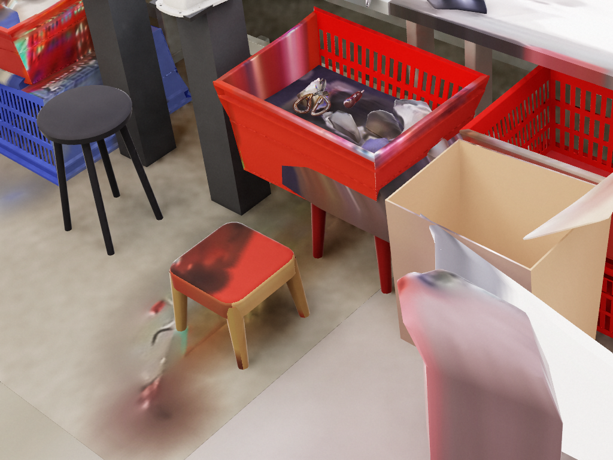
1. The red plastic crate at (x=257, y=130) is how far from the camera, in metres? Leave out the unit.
3.3
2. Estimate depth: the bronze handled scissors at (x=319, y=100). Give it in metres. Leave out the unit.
3.4
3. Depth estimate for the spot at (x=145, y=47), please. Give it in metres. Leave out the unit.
3.8
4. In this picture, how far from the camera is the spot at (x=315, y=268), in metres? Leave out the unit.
3.5
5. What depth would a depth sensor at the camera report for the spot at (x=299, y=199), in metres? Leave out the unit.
3.8
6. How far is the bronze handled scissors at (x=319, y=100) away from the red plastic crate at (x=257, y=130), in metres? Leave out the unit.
0.2
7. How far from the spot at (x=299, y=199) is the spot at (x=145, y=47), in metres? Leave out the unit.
0.7
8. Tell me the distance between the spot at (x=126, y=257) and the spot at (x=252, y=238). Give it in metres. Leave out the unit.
0.5
